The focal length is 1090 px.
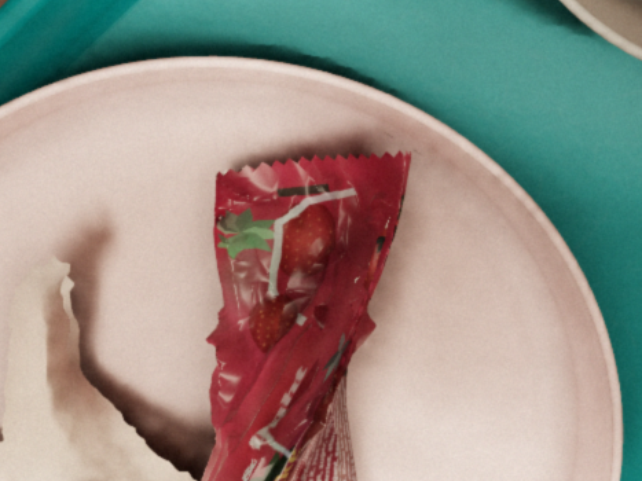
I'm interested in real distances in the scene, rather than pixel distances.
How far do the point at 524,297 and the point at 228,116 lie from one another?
80 mm

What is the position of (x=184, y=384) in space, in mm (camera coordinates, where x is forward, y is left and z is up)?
(257, 32, -34)

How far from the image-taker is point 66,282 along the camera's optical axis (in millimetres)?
233

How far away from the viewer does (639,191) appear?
0.256m

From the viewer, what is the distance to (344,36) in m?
0.241

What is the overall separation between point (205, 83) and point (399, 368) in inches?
3.24

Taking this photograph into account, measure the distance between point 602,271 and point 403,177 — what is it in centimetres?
6.8

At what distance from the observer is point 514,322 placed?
0.848 ft

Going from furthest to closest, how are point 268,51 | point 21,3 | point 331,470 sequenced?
1. point 331,470
2. point 268,51
3. point 21,3

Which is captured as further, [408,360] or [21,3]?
[408,360]

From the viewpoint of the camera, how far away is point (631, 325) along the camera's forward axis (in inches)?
10.42

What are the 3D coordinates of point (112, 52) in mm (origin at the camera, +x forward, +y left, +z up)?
(238, 46, 42)

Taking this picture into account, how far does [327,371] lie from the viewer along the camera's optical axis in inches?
8.76

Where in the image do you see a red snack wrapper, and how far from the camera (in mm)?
(278, 315), 236 mm

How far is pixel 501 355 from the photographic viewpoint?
26.1 centimetres

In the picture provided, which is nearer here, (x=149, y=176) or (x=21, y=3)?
(x=21, y=3)

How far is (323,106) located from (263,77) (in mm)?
19

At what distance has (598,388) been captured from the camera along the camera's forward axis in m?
0.247
